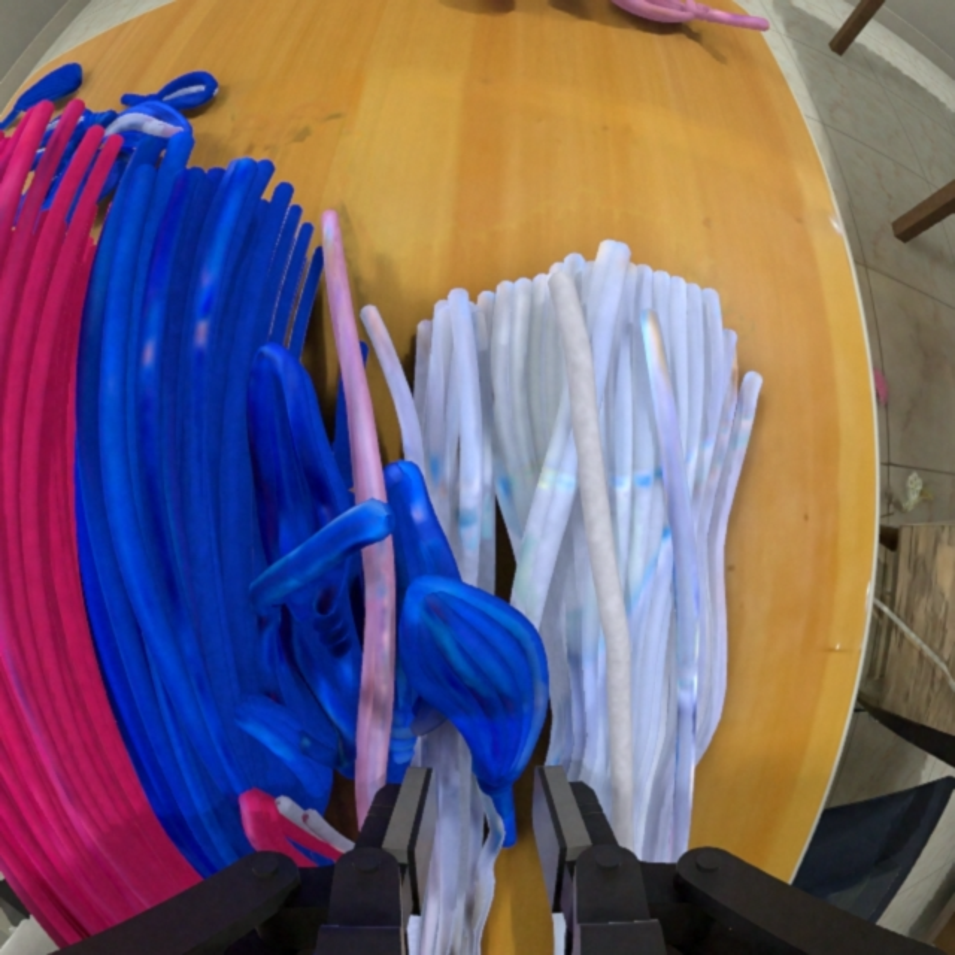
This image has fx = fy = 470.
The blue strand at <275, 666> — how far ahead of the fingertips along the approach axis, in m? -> Still 0.012 m.
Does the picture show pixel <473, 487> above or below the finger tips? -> Pixel <473, 487> appears above the finger tips in the picture.
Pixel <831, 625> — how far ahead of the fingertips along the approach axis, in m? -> Still 0.039 m.
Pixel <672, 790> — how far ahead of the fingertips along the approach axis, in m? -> Still 0.026 m.
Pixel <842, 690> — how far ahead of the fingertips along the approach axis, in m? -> Still 0.039 m.
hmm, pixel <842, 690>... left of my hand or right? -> Should be right.
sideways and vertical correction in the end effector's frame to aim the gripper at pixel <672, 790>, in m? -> Aligning the claw with pixel <672, 790> in gripper coordinates takes 0.064 m to the right and 0.019 m down.
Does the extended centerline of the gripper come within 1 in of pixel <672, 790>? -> No.
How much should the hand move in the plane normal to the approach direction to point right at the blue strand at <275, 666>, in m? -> Move the gripper 0.058 m to the left and 0.034 m up.
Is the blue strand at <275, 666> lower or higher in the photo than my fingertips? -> In the photo, the blue strand at <275, 666> appears higher than the fingertips.
